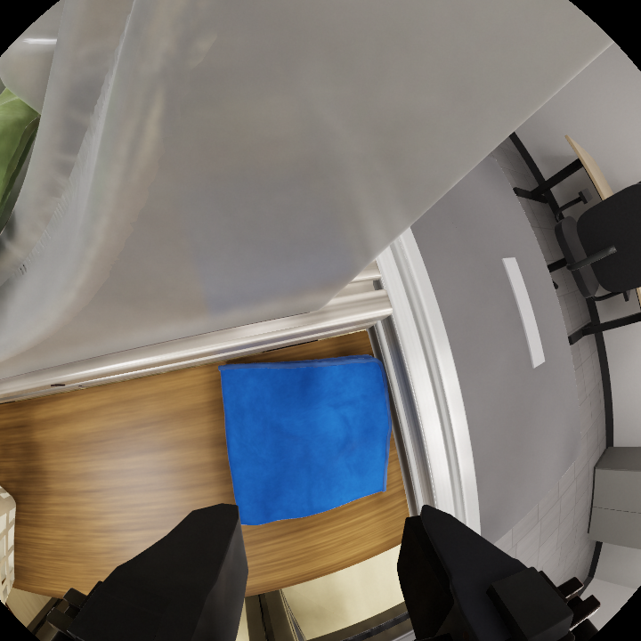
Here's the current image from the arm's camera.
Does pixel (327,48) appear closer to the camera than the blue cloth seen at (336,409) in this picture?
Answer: Yes
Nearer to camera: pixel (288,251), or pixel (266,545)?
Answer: Pixel (288,251)
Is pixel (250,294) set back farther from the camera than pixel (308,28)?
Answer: Yes
